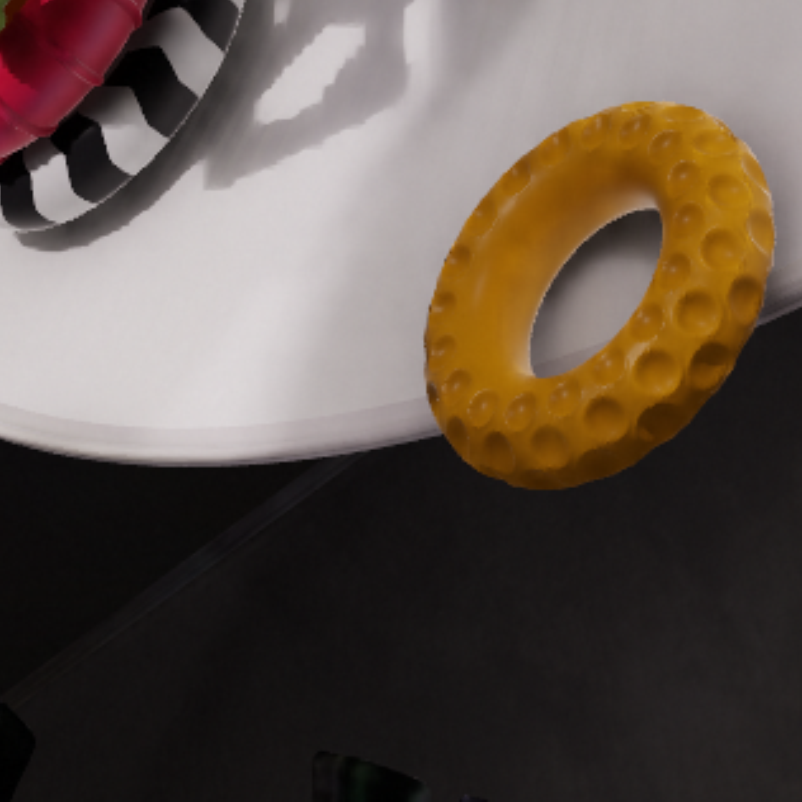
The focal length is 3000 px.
For a two-finger grasp, how wide is the dimpled ring at <724, 178>? I need it in cm. Return JSON. -> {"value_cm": 8.7}
Depth to the dimpled ring at <724, 178>, please. I need it in cm. Return JSON. -> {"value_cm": 60.2}
How far back from the lens is the red ring at <107, 6>? I need it in cm. Return JSON. -> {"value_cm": 75.6}
